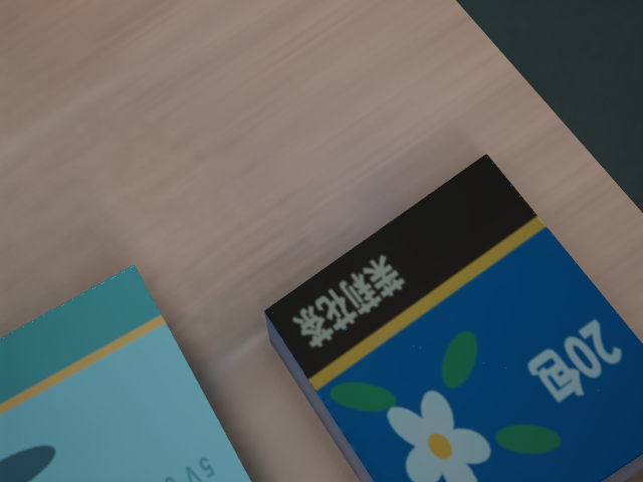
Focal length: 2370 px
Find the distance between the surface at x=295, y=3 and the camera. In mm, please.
1065 millimeters.

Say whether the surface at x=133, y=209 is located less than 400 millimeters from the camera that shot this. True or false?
False.

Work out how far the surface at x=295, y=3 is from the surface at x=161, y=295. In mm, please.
148 millimeters.

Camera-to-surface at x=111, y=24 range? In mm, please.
1064 millimeters.

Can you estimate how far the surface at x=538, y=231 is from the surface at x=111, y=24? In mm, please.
224 millimeters.

